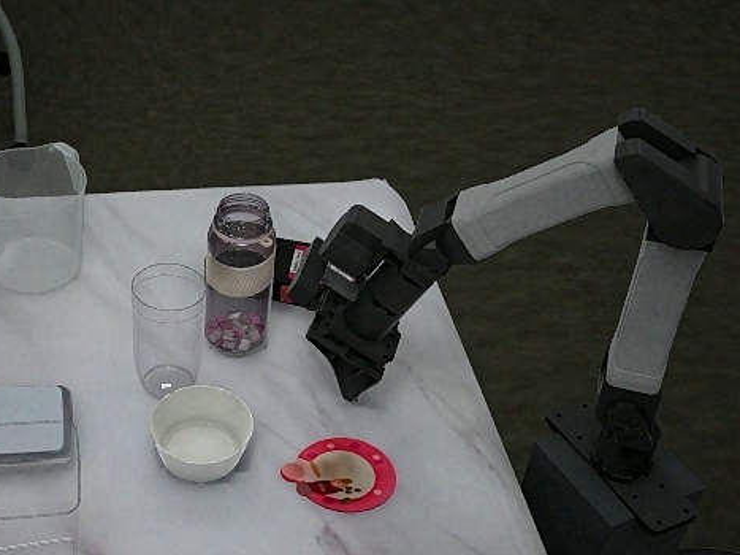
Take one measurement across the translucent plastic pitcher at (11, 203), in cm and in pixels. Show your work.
Actual size ≈ 18.4 cm
Edges: (6, 288), (15, 149)
Size in pixels = sqrt((15 - 6)^2 + (288 - 149)^2) = 139 px
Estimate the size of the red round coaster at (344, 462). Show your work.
Actual size ≈ 13.2 cm
Edges: (280, 474), (396, 474)
Size in pixels = 396 - 280 = 116 px
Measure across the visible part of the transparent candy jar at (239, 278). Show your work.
Actual size ≈ 20.3 cm
Edges: (238, 353), (242, 192)
Size in pixels = sqrt((242 - 238)^2 + (353 - 192)^2) = 161 px
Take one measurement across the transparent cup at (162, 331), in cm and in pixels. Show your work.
Actual size ≈ 8.0 cm
Edges: (133, 331), (204, 331)
Size in pixels = 204 - 133 = 71 px
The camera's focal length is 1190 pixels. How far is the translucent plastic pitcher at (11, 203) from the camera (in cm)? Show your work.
Distance from the camera = focal length * actual size / size in pixels = 1190 * 18.4 / 139 = 157.5 cm
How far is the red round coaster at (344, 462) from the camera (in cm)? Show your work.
Distance from the camera = focal length * actual size / size in pixels = 1190 * 13.2 / 116 = 135.4 cm
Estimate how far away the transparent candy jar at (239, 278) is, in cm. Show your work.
Distance from the camera = focal length * actual size / size in pixels = 1190 * 20.3 / 161 = 150.0 cm
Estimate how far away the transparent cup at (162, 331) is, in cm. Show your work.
Distance from the camera = focal length * actual size / size in pixels = 1190 * 8.0 / 71 = 134.1 cm
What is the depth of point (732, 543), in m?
2.231
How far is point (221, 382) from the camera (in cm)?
144.8
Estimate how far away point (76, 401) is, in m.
1.409
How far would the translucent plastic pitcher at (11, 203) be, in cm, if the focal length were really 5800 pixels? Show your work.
Distance from the camera = focal length * actual size / size in pixels = 5800 * 18.4 / 139 = 767.8 cm
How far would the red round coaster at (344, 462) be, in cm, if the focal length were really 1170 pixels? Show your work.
Distance from the camera = focal length * actual size / size in pixels = 1170 * 13.2 / 116 = 133.1 cm
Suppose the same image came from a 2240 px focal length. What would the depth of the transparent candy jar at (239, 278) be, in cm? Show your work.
Distance from the camera = focal length * actual size / size in pixels = 2240 * 20.3 / 161 = 282.4 cm
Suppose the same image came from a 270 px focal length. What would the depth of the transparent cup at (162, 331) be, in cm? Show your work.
Distance from the camera = focal length * actual size / size in pixels = 270 * 8.0 / 71 = 30.4 cm
